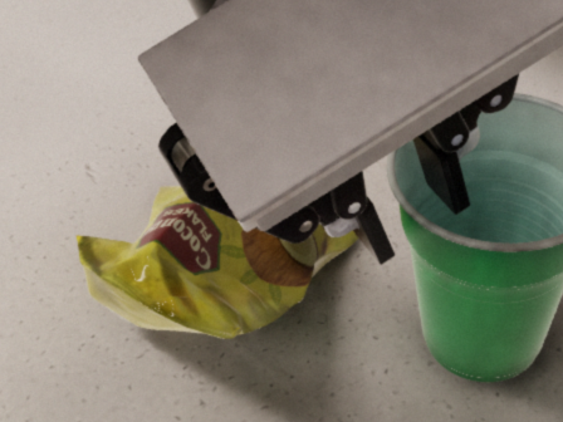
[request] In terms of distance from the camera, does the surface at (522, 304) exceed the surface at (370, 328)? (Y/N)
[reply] N
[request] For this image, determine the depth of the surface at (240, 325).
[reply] 38.9 centimeters
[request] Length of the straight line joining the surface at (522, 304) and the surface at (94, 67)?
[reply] 38.0 centimeters
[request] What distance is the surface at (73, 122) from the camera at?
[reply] 59.4 centimeters
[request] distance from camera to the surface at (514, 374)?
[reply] 42.7 centimeters
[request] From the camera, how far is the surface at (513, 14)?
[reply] 15.8 centimeters
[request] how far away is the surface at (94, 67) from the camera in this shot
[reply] 63.6 centimeters
